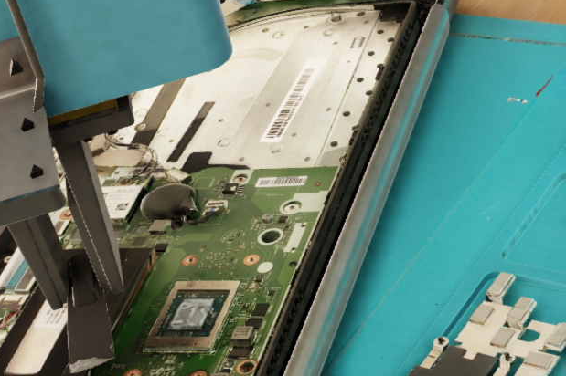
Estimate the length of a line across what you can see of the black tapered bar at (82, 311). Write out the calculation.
Real size ≈ 1.4 cm
Endpoints: (67, 313), (107, 310)
Apparent size = √((107 - 67)² + (313 - 310)²) = 40 px
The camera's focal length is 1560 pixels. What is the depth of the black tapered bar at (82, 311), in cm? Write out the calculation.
Depth = focal length · real size / apparent size = 1560 · 1.4 / 40 = 54.6 cm
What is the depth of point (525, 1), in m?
0.710
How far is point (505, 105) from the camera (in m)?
0.639
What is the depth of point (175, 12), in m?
0.454
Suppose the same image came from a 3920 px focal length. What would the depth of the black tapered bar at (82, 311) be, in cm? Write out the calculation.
Depth = focal length · real size / apparent size = 3920 · 1.4 / 40 = 137.2 cm
